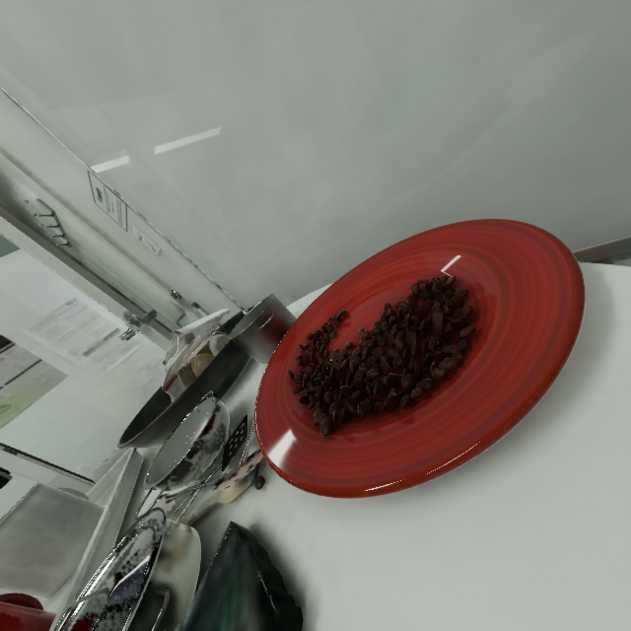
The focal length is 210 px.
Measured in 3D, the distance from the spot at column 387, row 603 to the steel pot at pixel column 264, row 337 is 24.0 centimetres.
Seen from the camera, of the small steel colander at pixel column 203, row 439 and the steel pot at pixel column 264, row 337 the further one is the steel pot.
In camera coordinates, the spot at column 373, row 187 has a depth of 35.2 centimetres.
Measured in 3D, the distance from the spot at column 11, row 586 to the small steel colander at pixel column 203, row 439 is 27.9 centimetres.
